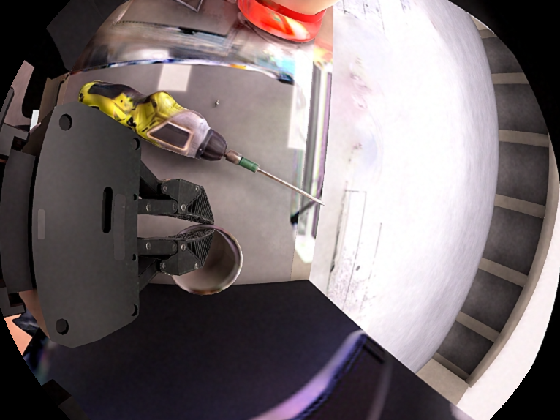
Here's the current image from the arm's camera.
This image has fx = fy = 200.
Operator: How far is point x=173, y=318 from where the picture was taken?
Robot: 19.6 cm.
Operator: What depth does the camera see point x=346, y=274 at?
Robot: 182.4 cm.
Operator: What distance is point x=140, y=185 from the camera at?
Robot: 9.9 cm.
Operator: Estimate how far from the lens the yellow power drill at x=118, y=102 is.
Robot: 15.6 cm.
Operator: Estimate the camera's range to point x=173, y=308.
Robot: 21.4 cm.
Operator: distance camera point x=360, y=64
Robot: 141.2 cm.
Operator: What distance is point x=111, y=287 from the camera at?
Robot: 5.2 cm.
